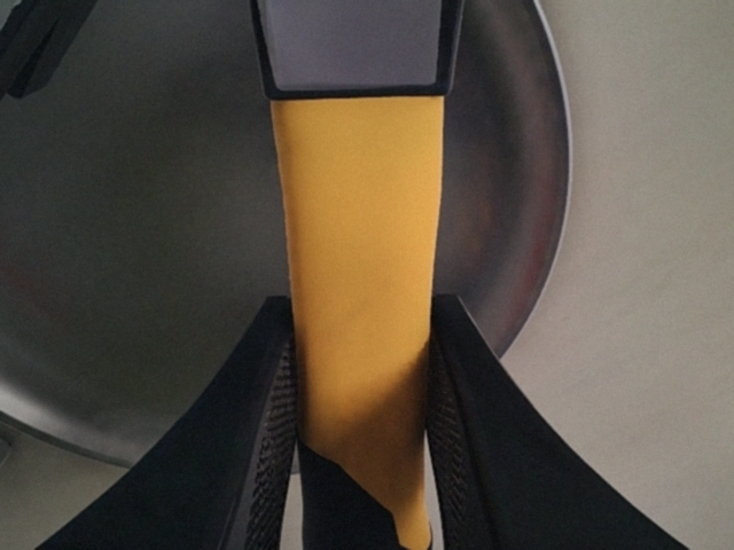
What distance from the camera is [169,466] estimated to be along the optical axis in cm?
7.3

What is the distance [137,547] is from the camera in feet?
0.198

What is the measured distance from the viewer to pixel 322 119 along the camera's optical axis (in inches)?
2.97

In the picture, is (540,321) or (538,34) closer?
(538,34)

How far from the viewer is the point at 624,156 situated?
16.0cm

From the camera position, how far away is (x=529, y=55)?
0.439ft

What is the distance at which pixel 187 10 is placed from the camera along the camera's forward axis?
0.138 meters

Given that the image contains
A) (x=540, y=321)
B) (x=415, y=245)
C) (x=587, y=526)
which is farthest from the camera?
(x=540, y=321)

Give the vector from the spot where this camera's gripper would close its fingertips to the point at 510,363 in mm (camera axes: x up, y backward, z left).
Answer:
(-19, -80, -50)

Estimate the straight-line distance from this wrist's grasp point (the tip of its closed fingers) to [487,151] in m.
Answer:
0.066

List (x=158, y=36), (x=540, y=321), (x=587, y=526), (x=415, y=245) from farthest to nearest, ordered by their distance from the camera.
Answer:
(x=540, y=321)
(x=158, y=36)
(x=415, y=245)
(x=587, y=526)

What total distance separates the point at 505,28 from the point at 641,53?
40 mm

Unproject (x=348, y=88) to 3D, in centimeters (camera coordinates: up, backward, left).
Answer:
(2.3, -7.2, 0.2)

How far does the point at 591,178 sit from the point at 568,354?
6.4 cm

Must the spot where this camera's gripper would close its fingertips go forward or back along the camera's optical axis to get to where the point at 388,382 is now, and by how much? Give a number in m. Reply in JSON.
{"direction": "back", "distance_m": 0.018}

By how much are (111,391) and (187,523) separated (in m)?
0.152

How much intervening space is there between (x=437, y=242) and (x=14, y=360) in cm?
14.2

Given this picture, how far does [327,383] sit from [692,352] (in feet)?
0.500

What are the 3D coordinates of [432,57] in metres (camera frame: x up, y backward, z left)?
(0.027, -0.071, -0.008)

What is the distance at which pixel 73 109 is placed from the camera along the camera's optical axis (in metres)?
0.150

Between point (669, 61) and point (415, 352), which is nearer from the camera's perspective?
point (415, 352)

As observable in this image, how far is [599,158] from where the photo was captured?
16.0cm

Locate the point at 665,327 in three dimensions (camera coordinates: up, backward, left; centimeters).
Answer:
(-1.7, -19.1, -9.9)

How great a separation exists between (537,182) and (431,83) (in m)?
0.088

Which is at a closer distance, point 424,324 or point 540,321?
point 424,324

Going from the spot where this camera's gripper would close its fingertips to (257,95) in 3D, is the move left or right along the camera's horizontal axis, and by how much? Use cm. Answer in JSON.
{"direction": "left", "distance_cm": 2.7}

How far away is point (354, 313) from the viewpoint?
3.63 inches
